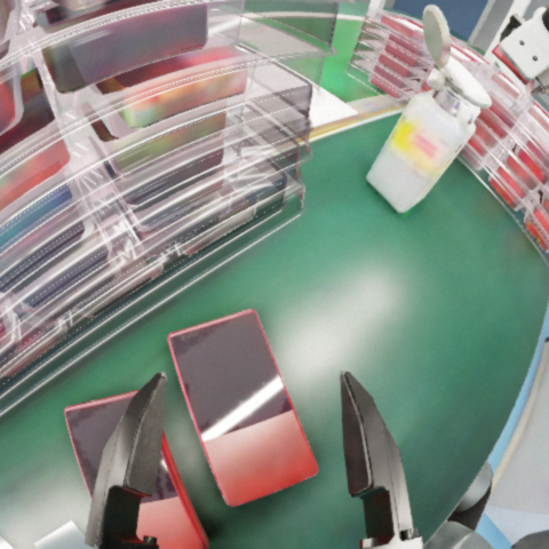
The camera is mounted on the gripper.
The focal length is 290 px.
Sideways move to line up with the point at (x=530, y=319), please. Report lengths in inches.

right 13in

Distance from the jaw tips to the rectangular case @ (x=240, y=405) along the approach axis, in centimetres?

1cm

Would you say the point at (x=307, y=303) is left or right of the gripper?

right

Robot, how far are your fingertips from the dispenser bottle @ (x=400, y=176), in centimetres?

22cm

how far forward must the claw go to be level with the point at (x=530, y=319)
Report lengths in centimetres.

8cm

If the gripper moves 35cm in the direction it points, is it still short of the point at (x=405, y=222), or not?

no

